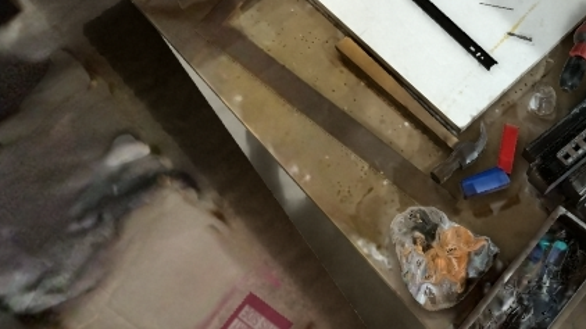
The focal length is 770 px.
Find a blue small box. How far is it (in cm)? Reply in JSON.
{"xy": [470, 190], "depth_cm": 133.0}
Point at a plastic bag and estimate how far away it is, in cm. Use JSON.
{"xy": [454, 253], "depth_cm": 125.2}
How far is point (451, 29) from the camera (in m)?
1.479
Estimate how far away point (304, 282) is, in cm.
149.0
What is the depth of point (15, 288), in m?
1.515
